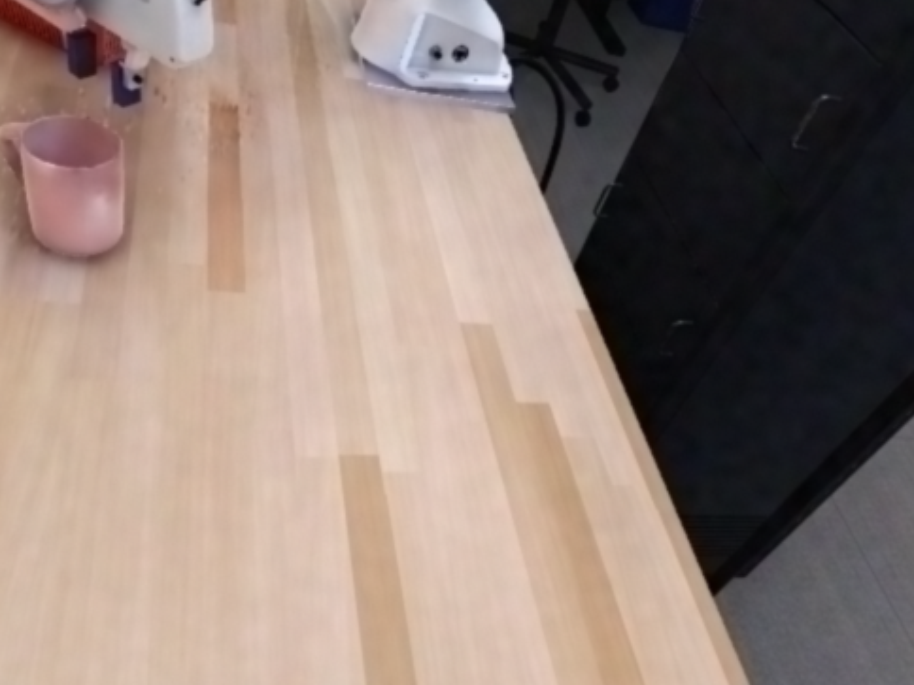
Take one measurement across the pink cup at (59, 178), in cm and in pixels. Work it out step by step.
Real span ≈ 11.7 cm
Endpoints: (59, 115), (59, 252)
Apparent span = 252 − 115 = 137 px
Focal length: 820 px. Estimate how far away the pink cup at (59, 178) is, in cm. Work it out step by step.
Depth = focal length × real span / apparent span = 820 × 11.7 / 137 = 70.0 cm
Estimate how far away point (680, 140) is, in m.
1.13
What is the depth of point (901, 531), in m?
1.92
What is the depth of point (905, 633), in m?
1.71
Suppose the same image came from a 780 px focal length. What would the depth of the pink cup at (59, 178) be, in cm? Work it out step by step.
Depth = focal length × real span / apparent span = 780 × 11.7 / 137 = 66.6 cm
